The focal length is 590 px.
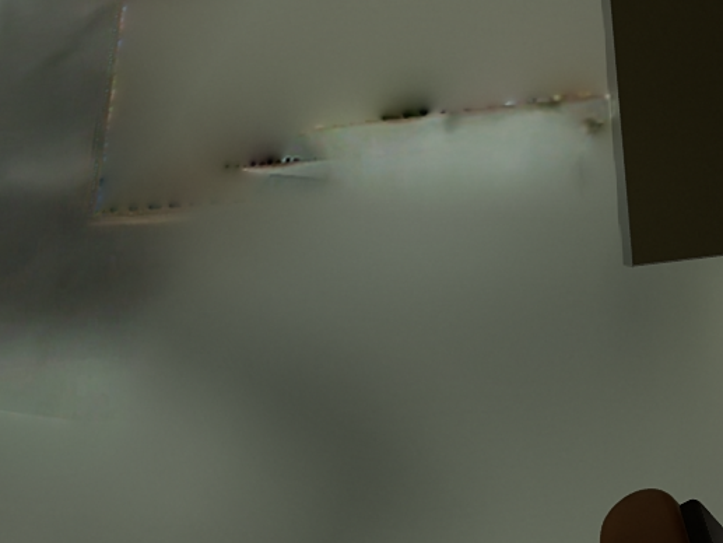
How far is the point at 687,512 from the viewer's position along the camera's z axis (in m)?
0.100

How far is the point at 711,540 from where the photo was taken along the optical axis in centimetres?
9.3

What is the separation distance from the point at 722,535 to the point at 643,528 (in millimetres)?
12

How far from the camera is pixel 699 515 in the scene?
0.098 metres

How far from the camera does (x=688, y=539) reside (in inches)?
3.76

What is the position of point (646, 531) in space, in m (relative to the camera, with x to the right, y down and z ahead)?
(0.049, 0.044, 0.102)

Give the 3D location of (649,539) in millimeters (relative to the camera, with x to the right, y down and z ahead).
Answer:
(48, 45, 100)

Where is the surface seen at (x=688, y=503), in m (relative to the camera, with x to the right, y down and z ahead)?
(0.056, 0.040, 0.101)

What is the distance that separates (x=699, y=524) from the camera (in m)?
0.096

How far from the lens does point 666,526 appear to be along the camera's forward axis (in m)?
0.099

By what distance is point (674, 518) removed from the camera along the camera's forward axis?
0.327ft

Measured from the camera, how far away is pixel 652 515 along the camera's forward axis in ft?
0.340

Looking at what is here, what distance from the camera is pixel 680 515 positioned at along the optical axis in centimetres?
10.1
